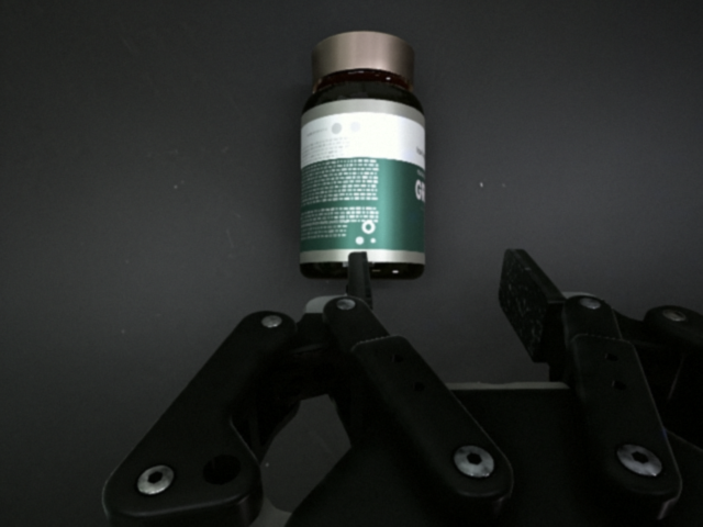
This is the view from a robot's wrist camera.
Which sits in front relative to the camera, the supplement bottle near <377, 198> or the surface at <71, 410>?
the supplement bottle near <377, 198>

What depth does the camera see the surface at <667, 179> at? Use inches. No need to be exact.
approximately 11 inches

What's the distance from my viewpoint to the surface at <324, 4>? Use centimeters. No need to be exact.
approximately 28 centimeters

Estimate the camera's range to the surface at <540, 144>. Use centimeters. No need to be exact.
approximately 28 centimeters

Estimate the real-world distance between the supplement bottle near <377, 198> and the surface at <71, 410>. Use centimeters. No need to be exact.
approximately 21 centimeters

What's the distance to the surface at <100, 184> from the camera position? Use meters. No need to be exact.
approximately 0.28 meters

